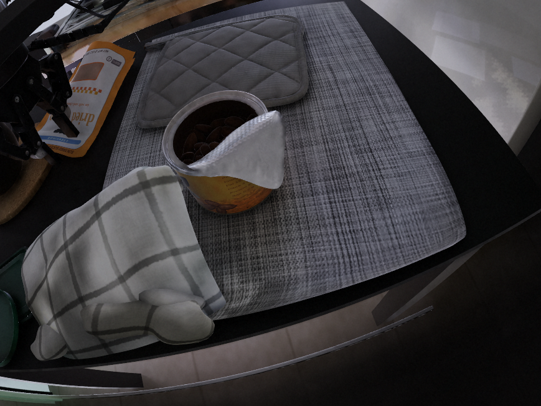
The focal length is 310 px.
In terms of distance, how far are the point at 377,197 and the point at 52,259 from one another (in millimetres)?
252

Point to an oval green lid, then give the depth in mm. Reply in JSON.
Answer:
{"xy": [0, 344], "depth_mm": 218}

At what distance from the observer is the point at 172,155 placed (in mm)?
223

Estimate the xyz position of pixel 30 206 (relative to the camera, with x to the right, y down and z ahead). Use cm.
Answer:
(-30.6, 0.8, 31.4)

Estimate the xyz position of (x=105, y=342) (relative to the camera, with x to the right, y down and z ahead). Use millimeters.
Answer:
(-118, 101, 186)

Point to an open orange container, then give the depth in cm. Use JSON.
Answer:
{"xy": [254, 168], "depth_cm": 20.5}

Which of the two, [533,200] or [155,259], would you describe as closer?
[155,259]

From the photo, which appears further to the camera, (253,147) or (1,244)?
(1,244)

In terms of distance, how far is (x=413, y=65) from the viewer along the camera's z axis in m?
0.321

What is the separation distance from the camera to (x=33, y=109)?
442 mm

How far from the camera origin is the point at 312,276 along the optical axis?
0.220m

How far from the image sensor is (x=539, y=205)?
0.209 meters

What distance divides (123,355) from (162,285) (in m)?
0.088

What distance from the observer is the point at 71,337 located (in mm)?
184

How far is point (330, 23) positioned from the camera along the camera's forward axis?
38.6 centimetres

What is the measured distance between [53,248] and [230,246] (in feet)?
0.452

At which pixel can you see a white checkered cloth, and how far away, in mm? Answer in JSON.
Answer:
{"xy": [150, 282], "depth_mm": 186}

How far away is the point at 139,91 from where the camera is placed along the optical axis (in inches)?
14.90

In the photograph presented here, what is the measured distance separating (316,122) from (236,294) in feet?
0.581

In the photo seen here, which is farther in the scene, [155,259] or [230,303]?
[230,303]
